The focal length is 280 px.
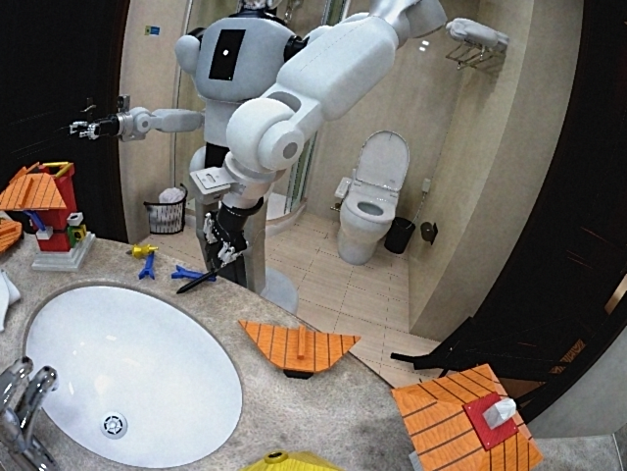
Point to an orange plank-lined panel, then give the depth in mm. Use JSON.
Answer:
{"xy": [288, 354], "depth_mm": 425}

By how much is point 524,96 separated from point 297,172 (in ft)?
5.529

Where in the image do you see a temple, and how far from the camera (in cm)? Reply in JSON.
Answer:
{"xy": [65, 221], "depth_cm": 44.9}

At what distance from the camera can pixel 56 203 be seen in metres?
0.356

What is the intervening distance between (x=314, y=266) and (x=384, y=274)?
555 millimetres

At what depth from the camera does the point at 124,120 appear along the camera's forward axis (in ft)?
2.124

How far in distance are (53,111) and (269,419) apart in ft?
5.458

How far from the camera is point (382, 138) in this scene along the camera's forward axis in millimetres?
2060

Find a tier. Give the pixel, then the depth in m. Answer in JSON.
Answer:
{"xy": [475, 425], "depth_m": 0.211}

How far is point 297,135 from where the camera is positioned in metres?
0.316

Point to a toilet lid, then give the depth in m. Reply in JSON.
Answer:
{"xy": [377, 164], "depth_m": 2.126}

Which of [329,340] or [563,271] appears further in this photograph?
[563,271]

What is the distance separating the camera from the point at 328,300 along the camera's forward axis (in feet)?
5.794

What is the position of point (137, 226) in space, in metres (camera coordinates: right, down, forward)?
(-1.268, -0.067, 1.762)

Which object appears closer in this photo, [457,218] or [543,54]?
[543,54]

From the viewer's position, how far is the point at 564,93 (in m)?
0.807

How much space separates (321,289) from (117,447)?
157.7cm

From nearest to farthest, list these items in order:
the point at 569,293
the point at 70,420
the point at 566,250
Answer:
the point at 70,420
the point at 566,250
the point at 569,293

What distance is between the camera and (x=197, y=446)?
0.373 meters

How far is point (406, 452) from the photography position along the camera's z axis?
12.64 inches

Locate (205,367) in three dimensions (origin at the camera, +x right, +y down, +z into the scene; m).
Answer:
(-0.208, 0.254, 0.475)
